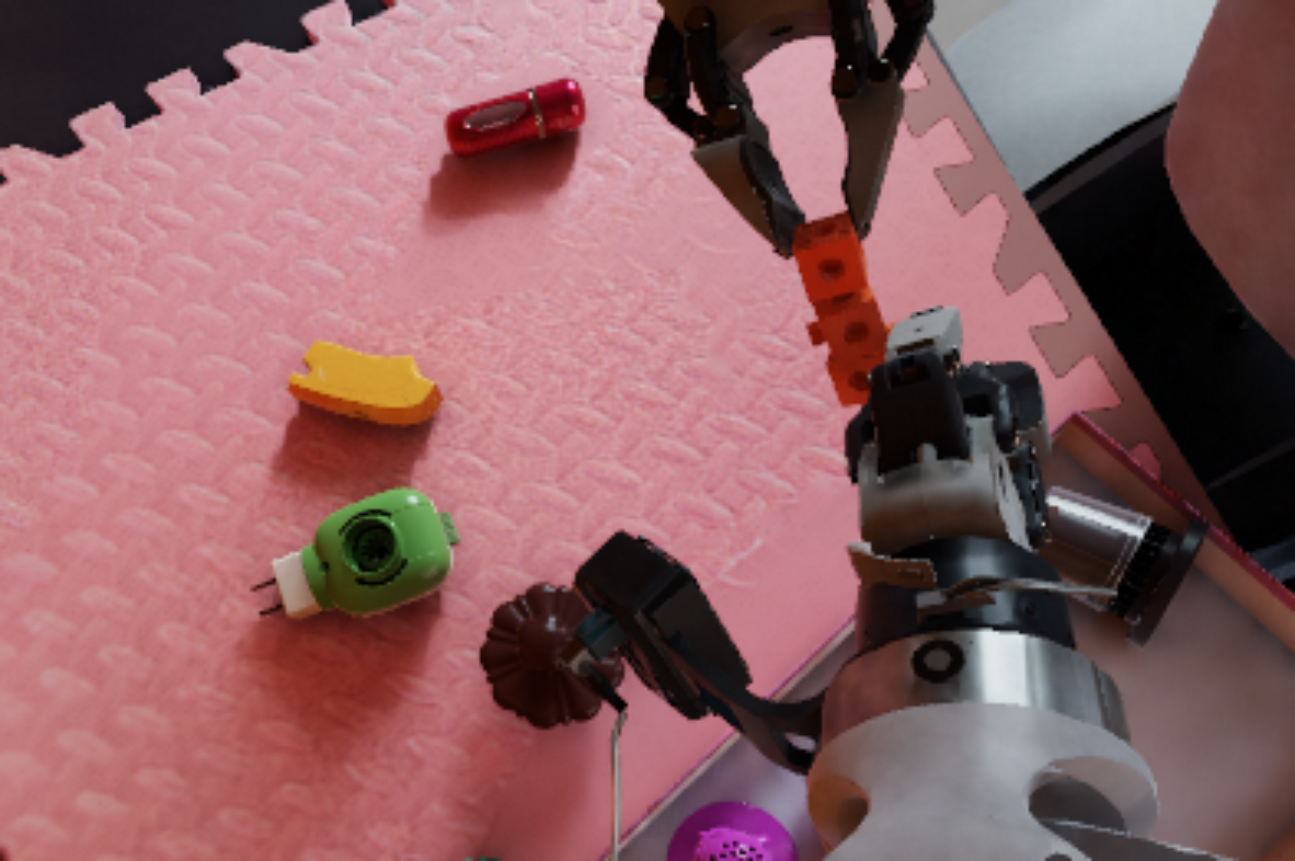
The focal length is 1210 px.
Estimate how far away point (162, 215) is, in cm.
65.2
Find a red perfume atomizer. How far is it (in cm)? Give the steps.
Location: (488, 116)
Opposite edges: (447, 138), (538, 112)
Size in pixels = sqrt((538 - 447)**2 + (138 - 112)**2) = 95 px
True size ~ 4.8 cm
Depth = focal length * true size / size in pixels = 1210 * 4.8 / 95 = 61.1 cm
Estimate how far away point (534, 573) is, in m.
0.579
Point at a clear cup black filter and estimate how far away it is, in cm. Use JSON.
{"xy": [1148, 589], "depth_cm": 49.5}
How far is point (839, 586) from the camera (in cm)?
55.8
